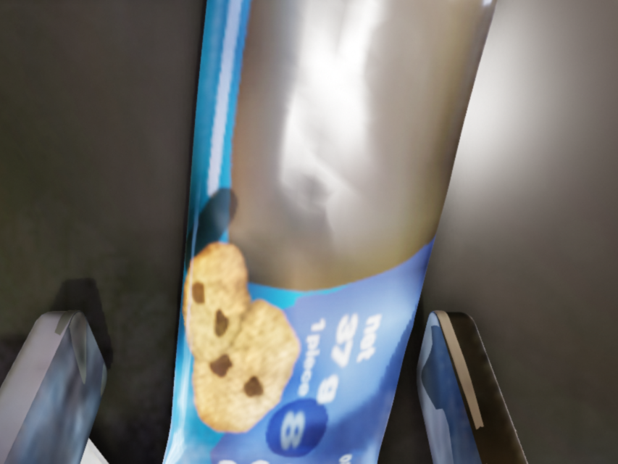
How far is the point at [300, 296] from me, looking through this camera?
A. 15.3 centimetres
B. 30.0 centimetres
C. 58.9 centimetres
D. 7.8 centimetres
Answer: D
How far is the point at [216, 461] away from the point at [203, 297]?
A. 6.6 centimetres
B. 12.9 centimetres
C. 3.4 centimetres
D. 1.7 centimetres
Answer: C
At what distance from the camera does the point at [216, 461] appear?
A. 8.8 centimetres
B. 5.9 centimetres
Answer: A
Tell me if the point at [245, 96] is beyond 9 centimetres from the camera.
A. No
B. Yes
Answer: A
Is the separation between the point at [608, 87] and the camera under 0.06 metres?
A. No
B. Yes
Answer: A
